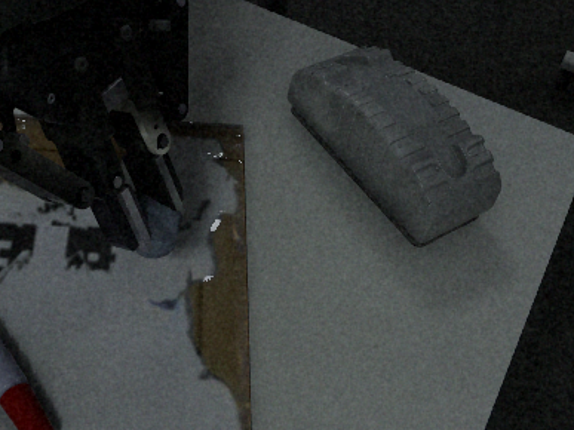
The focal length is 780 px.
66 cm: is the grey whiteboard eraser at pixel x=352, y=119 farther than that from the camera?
no
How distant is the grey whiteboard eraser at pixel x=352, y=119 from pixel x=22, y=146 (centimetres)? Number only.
22.0
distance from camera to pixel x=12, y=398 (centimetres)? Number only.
35.3
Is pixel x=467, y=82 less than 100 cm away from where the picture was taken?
no
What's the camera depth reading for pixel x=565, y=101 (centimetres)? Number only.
173.7
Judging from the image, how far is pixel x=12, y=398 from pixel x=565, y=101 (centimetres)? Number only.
160.0
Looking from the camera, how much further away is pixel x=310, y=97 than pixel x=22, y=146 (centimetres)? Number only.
19.4
